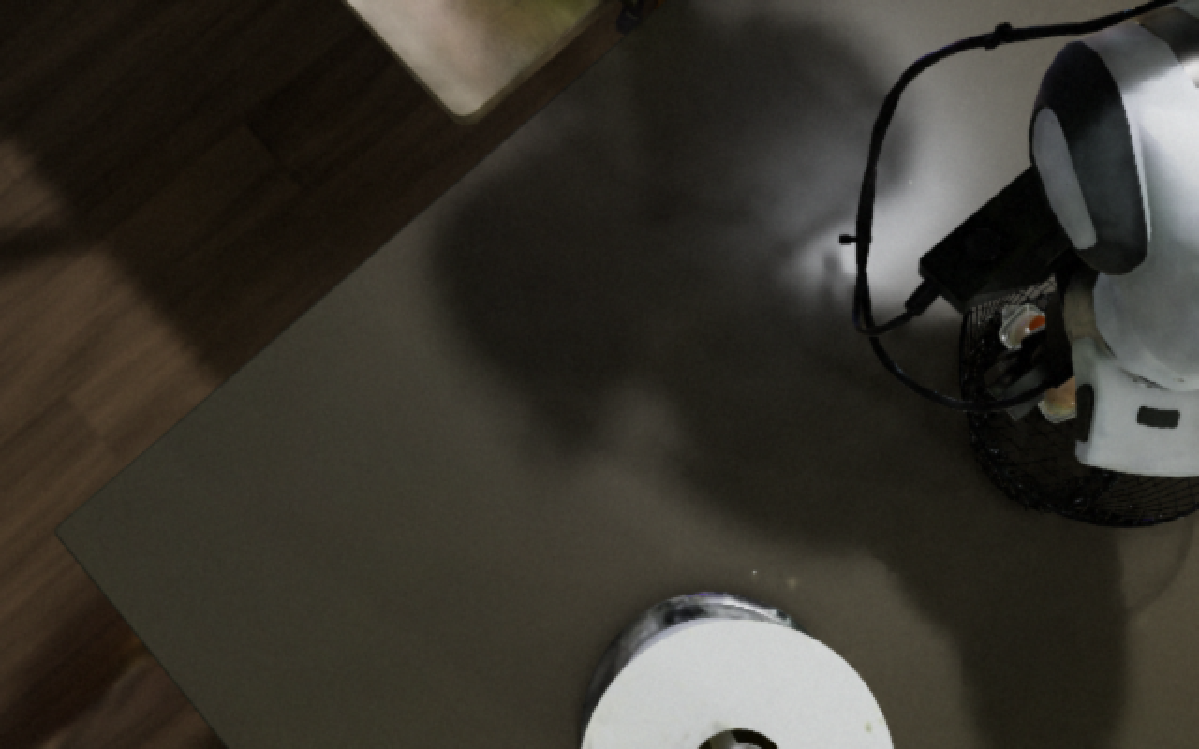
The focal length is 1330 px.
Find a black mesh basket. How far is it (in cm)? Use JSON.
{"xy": [1025, 500], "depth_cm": 87.6}
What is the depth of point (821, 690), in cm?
58.7
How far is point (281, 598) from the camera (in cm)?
91.4
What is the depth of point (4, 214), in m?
1.967
